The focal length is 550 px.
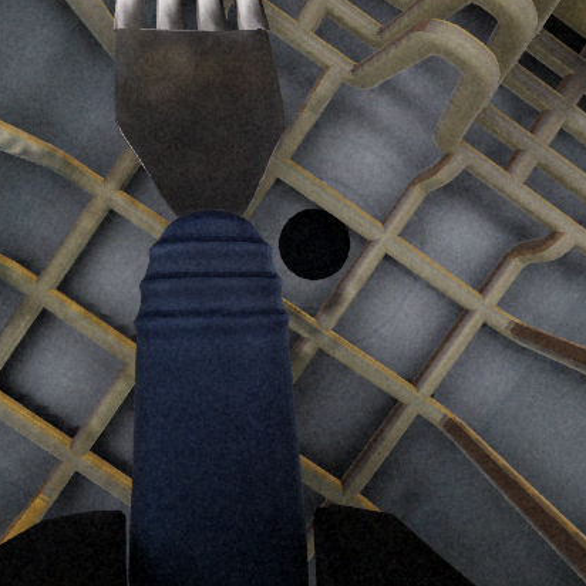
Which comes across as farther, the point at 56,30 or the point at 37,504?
the point at 37,504

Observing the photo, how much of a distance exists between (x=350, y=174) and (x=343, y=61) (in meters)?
0.03

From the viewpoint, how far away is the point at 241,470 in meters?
0.07

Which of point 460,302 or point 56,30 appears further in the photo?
point 460,302

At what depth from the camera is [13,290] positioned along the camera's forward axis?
0.12 m

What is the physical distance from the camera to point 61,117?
0.10 meters

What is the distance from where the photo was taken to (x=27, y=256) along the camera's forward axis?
11.9 cm

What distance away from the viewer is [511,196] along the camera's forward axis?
10.6cm

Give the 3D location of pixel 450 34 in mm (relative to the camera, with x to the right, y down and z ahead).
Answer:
(21, -35, 74)

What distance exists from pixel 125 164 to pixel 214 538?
0.07 metres

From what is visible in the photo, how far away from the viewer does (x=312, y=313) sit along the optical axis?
0.13 m

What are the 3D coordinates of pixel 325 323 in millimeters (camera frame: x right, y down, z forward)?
(6, 6, 116)

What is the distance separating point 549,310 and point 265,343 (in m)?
0.08

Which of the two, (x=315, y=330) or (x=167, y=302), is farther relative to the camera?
(x=315, y=330)

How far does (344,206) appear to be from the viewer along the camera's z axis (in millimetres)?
114

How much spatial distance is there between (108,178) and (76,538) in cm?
7.0

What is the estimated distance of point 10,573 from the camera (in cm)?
5.7

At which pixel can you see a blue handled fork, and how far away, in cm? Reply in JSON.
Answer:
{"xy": [238, 438], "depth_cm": 6.7}
